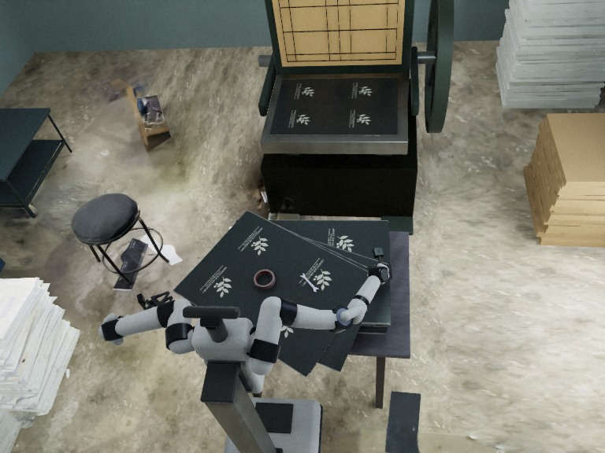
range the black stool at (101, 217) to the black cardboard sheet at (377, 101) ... 6.1 ft
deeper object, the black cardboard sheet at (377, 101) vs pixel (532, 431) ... the black cardboard sheet at (377, 101)
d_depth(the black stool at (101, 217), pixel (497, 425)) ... 1.6 ft
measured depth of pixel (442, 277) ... 10.7 ft
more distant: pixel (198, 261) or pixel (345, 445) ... pixel (198, 261)
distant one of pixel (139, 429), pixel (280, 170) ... pixel (280, 170)
